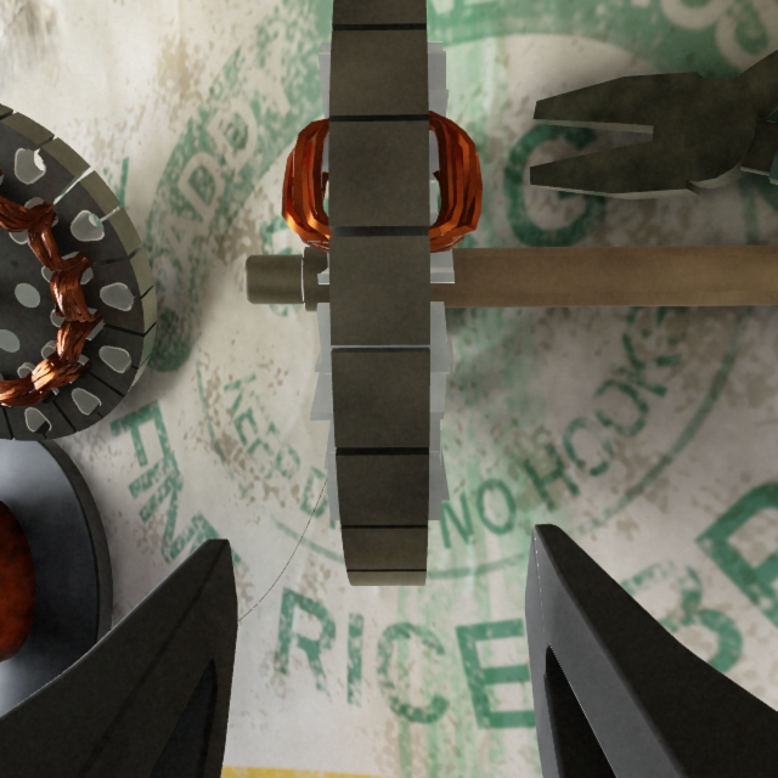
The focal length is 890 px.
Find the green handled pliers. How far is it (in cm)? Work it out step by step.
Position in the image: (729, 144)
Edges: (648, 75), (665, 196)
Span in the image = √((665 - 648)² + (196 - 75)²) = 122 px
Actual span ≈ 2.7 cm
Depth = focal length × actual span / span in the image = 890 × 2.7 / 122 = 19.7 cm
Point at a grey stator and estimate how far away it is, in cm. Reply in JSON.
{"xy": [383, 322], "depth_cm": 12.5}
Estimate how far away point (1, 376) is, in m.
0.314
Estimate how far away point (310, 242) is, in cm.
14.8
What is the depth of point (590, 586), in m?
0.090
